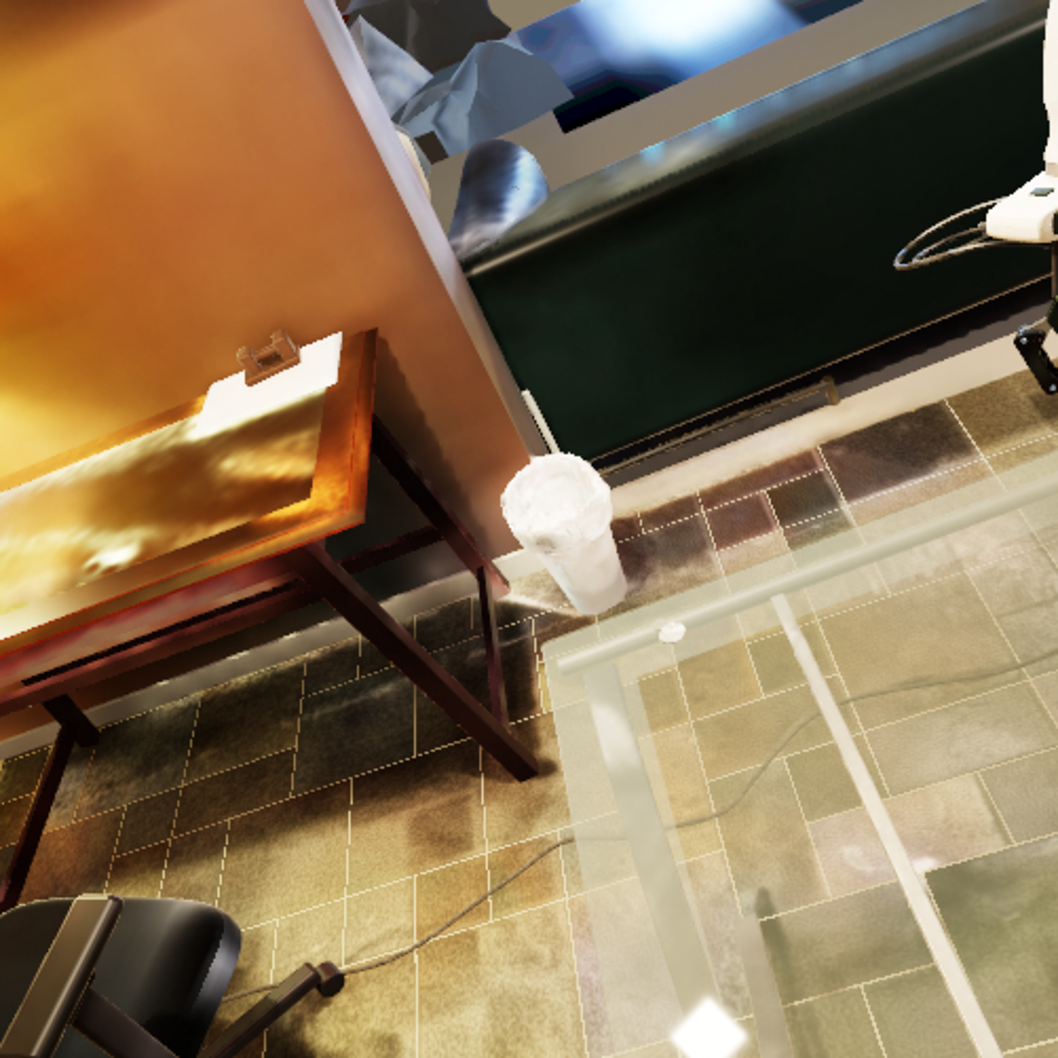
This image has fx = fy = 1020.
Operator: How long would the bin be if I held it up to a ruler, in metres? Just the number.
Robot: 0.4
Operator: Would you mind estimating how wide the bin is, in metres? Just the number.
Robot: 0.2
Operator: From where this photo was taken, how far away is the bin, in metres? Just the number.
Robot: 2.3
